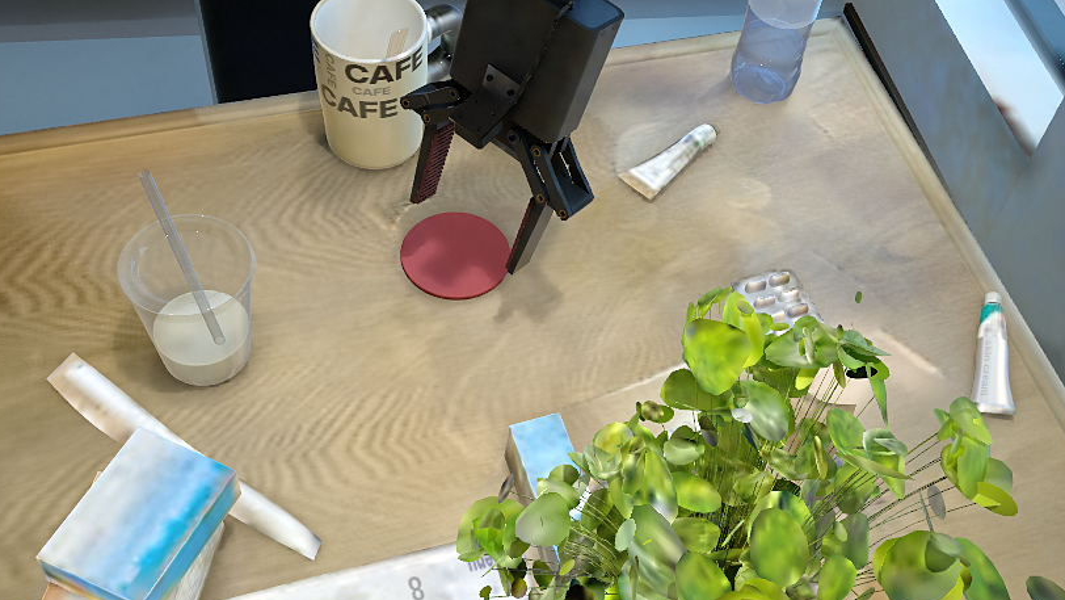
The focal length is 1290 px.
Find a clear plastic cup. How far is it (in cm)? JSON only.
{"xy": [189, 315], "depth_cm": 85.8}
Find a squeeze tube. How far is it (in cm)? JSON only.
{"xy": [655, 175], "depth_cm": 112.7}
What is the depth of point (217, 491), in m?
0.819
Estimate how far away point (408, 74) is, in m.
1.019
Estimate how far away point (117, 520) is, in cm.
79.6
